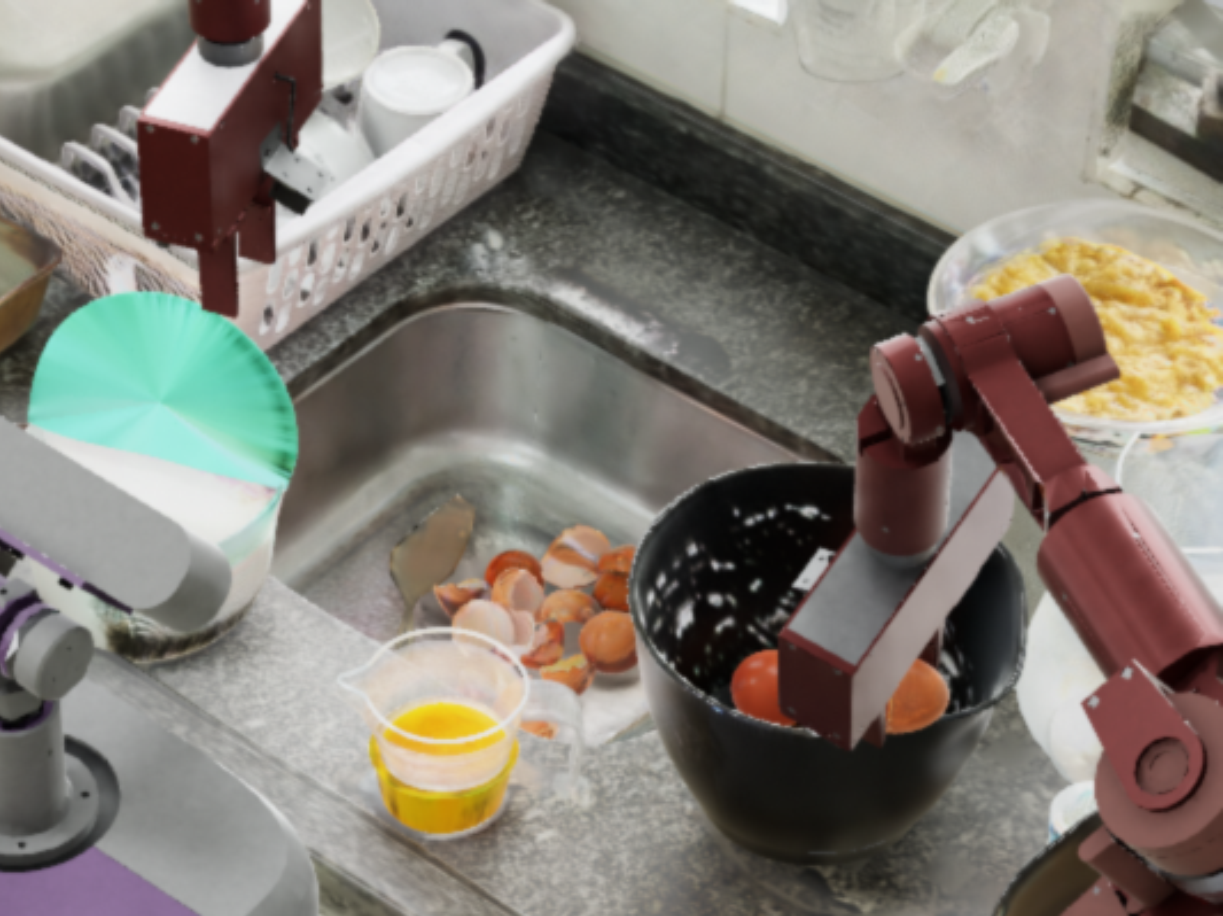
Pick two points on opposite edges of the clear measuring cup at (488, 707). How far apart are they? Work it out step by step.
Physical span: about 13.1 cm
Opposite edges: (355, 712), (580, 704)
Apparent span = sqrt((580 - 355)^2 + (712 - 704)^2) = 225 px
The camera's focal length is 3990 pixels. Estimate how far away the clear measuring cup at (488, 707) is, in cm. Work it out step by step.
Distance = focal length * physical span / apparent span = 3990 * 13.1 / 225 = 232.3 cm
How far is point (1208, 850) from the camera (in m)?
1.533
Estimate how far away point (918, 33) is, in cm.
243.2
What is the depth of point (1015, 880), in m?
2.109
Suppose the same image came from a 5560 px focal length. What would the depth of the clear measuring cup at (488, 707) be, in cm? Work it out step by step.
Distance = focal length * physical span / apparent span = 5560 * 13.1 / 225 = 323.7 cm
